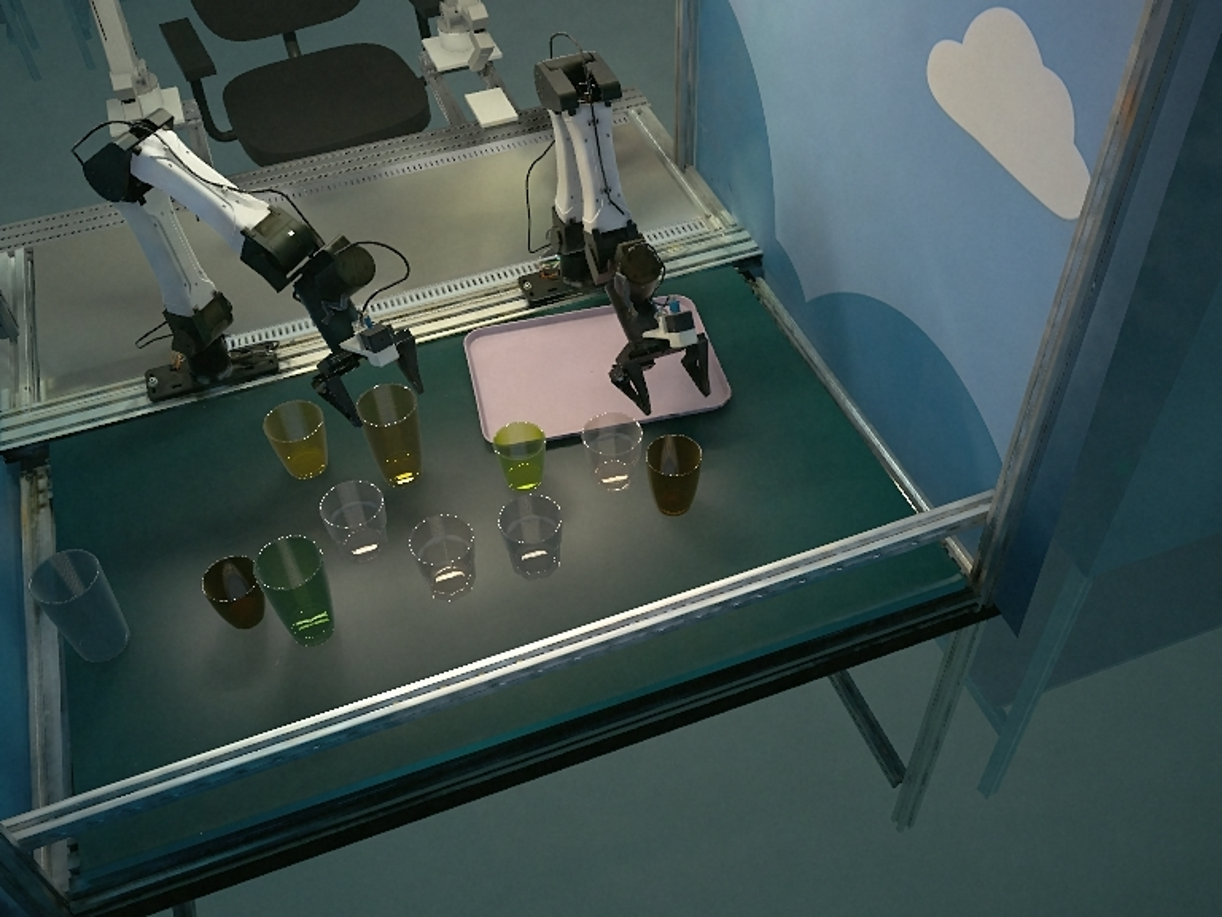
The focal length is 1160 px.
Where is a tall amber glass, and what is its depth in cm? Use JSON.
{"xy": [401, 465], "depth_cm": 162.0}
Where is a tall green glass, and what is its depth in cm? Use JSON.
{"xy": [298, 580], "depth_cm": 147.7}
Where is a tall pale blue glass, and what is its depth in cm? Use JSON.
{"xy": [88, 618], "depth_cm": 140.7}
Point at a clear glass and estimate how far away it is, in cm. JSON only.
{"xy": [438, 540], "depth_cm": 152.9}
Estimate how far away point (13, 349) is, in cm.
191.2
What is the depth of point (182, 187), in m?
1.496
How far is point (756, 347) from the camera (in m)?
1.840
